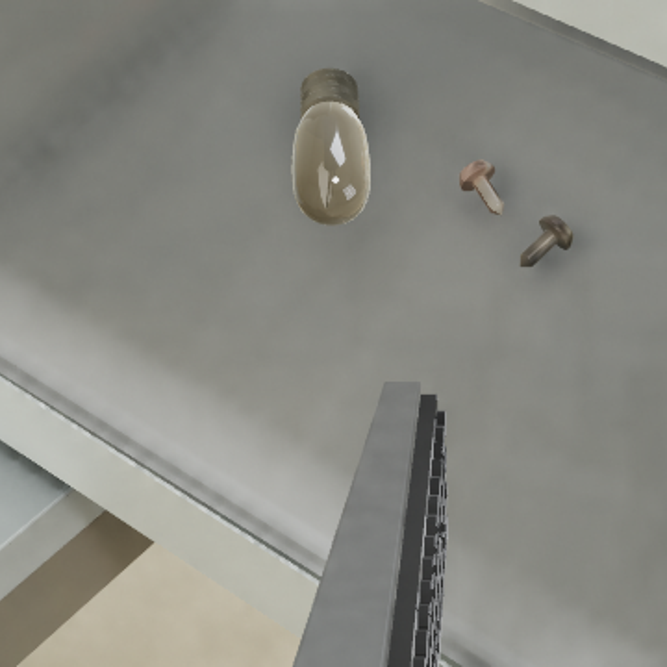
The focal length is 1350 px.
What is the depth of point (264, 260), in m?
0.302
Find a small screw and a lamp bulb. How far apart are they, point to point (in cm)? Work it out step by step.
Small screw: at (549, 239), depth: about 29.6 cm
Lamp bulb: at (332, 102), depth: about 31.0 cm
Offset across the image: about 5.9 cm
Depth offset = 31.0 - 29.6 = 1.4 cm
Distance = sqrt(offset across the image^2 + depth offset^2) = sqrt(5.9^2 + 1.4^2) = 6.1 cm
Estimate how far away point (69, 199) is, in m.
0.314
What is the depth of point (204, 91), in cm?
33.6
